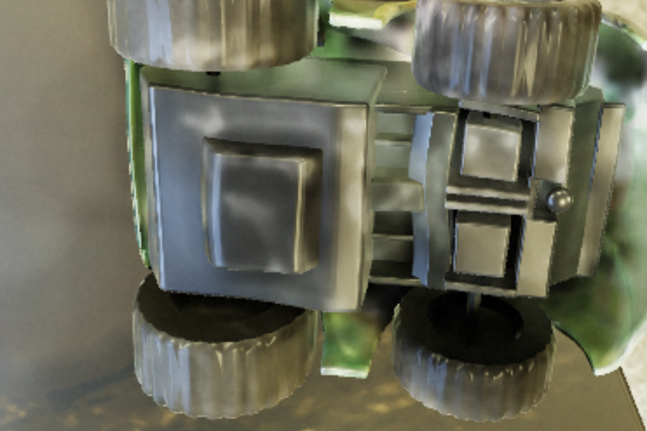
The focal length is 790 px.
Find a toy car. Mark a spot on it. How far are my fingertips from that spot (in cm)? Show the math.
Where the fingertips would meet: pixel (341, 222), depth ≈ 9.5 cm
Toy car: pixel (558, 150), depth ≈ 10.8 cm
Ahead = object depth - fingertip depth = 10.8 - 9.5 = 1.3 cm
Right of the fingertips ≈ 3.0 cm
Down from the fingertips ≈ -0.8 cm
Straight-line distance = √(ahead² + right² + down²) = √(1.3² + 3.0² + (-0.8)²) = 3.4 cm
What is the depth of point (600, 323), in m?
0.123
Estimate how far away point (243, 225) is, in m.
0.105
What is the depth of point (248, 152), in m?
0.102
